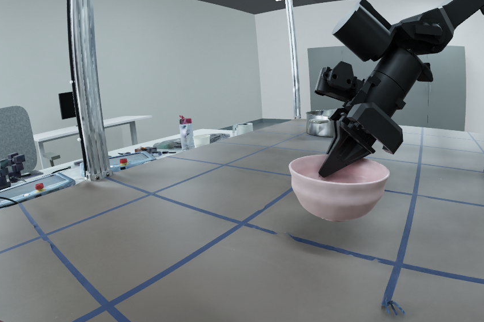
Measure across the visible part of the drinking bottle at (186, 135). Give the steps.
True span ≈ 13.0 cm
Edge pixels: (185, 118), (188, 146)
Span in the image = √((188 - 185)² + (146 - 118)²) = 28 px
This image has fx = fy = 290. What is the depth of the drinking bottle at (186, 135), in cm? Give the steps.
Distance = focal length · true span / span in the image = 290 · 13.0 / 28 = 134.6 cm
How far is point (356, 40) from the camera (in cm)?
29.9
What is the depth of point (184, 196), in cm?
57.3
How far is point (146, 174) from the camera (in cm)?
74.4
